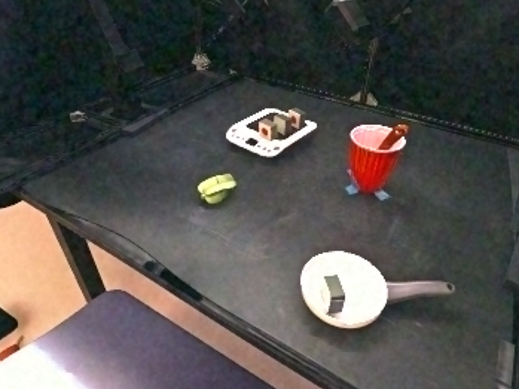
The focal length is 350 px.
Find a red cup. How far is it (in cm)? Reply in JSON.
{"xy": [382, 164], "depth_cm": 63.6}
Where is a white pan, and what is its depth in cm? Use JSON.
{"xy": [366, 297], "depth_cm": 49.5}
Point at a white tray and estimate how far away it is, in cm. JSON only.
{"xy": [246, 128], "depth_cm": 82.2}
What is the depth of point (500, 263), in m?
0.559
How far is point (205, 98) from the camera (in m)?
1.039
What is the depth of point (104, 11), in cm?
76.6
